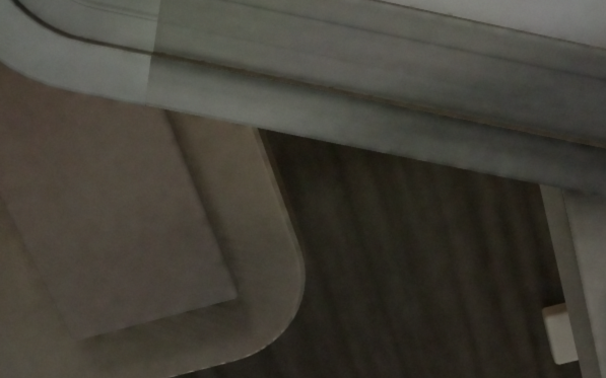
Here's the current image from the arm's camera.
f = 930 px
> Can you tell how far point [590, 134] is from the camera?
approx. 108 mm
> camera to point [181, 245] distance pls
approx. 426 mm
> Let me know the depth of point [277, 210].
approx. 431 mm
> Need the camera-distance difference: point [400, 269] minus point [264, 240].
approx. 551 mm
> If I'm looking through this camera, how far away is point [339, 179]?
approx. 947 mm
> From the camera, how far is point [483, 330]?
approx. 1019 mm
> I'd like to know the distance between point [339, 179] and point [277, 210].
approx. 518 mm
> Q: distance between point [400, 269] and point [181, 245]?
approx. 587 mm
